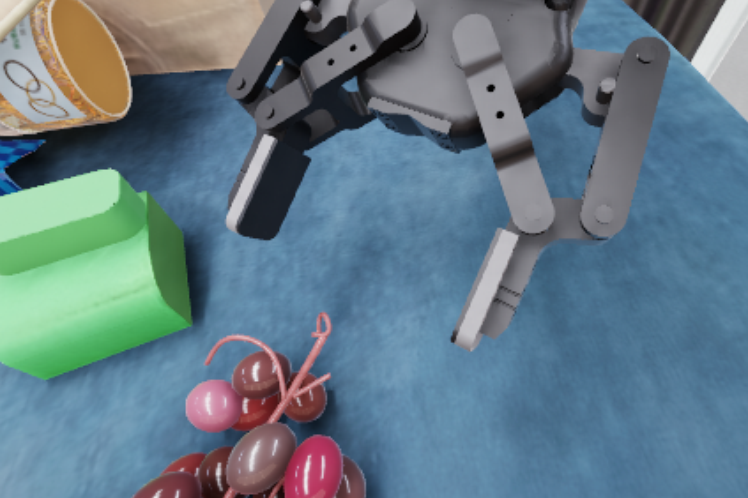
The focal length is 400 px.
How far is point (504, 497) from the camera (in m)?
0.153
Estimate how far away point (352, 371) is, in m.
0.181
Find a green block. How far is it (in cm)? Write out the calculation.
Pixel: (83, 241)
Endpoints: (47, 183), (109, 356)
Size in pixels = √((109 − 47)² + (356 − 183)²) = 184 px
Actual size ≈ 8.1 cm
Distance = focal length × actual size / size in pixels = 400 × 8.1 / 184 = 17.6 cm
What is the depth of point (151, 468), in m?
0.159
